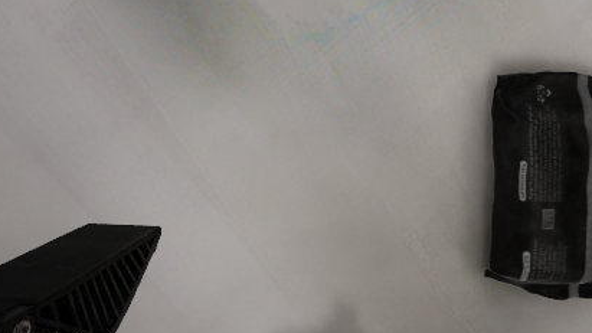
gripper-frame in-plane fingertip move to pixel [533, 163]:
16.6 cm right and 4.0 cm down
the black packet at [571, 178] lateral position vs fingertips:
18.7 cm right
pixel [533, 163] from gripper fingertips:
20.5 cm
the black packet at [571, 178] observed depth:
28.7 cm
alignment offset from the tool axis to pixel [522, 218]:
16.2 cm right and 7.3 cm down
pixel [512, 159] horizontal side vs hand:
right
